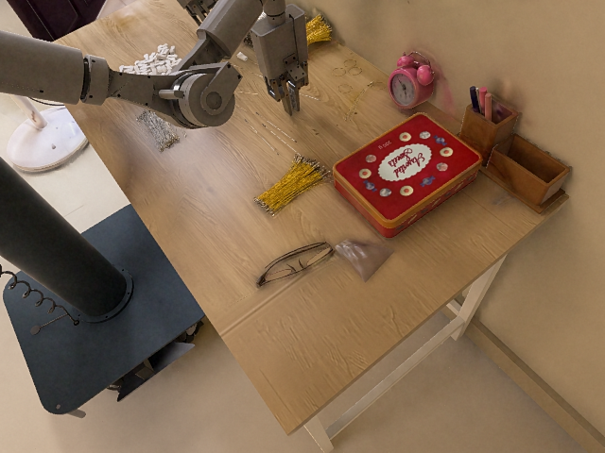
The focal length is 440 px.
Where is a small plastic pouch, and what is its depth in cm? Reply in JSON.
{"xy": [356, 257], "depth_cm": 73.3}
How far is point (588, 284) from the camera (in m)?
0.843
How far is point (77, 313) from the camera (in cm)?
129.6
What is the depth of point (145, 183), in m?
0.890
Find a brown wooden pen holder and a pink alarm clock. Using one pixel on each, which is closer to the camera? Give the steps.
Brown wooden pen holder: pixel (507, 167), depth ≈ 75.1 cm
Pink alarm clock: pixel (410, 87), depth ≈ 86.5 cm
Comparison: 75.1 < 86.5
Closer: brown wooden pen holder
